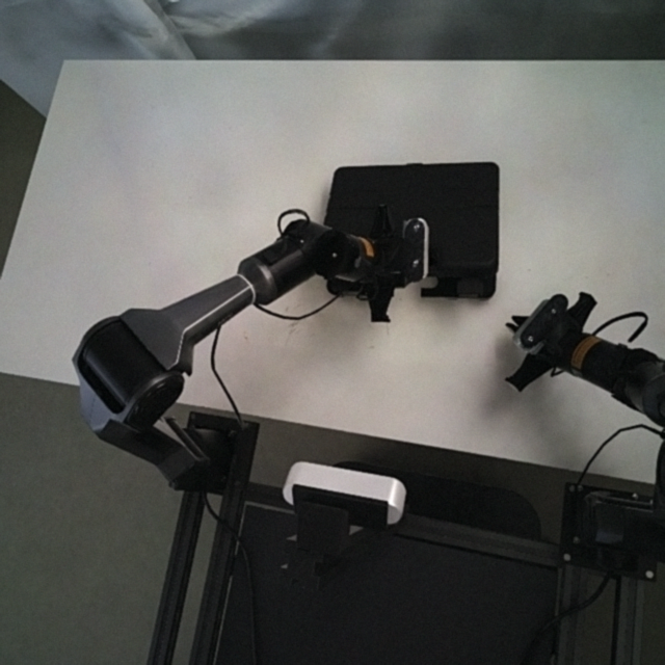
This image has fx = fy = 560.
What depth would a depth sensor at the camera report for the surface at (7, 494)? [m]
Approximately 1.857 m.
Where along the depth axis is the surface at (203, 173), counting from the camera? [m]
Its depth is about 1.090 m.
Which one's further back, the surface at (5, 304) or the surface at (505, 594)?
The more distant is the surface at (5, 304).
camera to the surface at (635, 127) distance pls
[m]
Close to 0.923 m.
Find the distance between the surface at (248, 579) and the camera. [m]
Roughly 0.918 m from the viewpoint.
